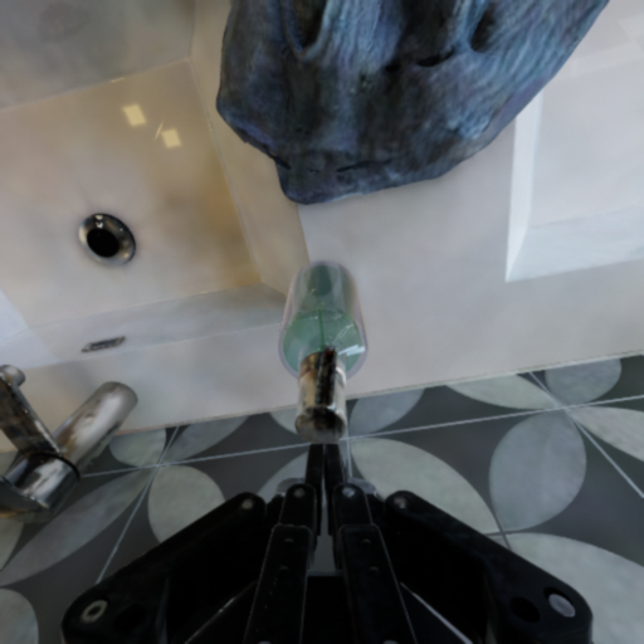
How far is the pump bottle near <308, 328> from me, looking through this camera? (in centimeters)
Relative to the camera, the pump bottle near <308, 328> sits at a depth of 22.9 centimeters.
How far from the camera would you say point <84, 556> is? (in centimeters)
Relative to the camera, point <84, 556> sits at a depth of 30.2 centimeters.
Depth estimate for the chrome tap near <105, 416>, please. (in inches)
Seen from the camera, the chrome tap near <105, 416> lies at a depth of 14.2 inches.
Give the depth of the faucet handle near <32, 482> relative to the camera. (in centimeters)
The z-distance from the camera to the faucet handle near <32, 482> is 27.9 centimeters.
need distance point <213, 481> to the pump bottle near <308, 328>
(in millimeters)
The vector from point <213, 481> to the pump bottle near <308, 328> has a length of 227 millimeters.
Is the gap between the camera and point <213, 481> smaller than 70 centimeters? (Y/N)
Y
